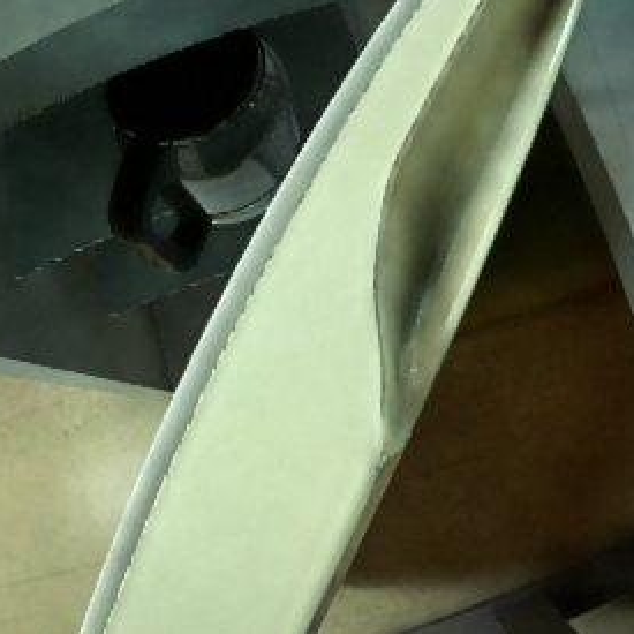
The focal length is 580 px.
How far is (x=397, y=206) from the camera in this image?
0.128m

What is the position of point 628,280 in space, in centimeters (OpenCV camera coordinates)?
(14.8, -2.2, 25.1)

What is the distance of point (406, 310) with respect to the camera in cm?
13.9

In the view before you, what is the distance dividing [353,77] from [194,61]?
0.304 meters

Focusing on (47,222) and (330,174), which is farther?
(47,222)

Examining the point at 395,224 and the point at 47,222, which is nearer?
the point at 395,224

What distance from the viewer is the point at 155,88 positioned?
15.37 inches

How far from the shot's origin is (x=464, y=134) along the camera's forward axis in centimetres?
14.6

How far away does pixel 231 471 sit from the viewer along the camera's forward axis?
10.8 centimetres

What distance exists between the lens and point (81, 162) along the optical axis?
0.572 m

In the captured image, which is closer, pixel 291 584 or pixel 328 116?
pixel 291 584

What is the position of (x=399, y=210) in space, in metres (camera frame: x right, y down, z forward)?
(0.018, -0.024, 0.130)

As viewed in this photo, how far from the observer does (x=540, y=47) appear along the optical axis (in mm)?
152

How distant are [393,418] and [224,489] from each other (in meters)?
0.040

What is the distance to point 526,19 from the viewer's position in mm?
153

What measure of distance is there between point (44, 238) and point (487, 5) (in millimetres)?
539

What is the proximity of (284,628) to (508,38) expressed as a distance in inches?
6.39
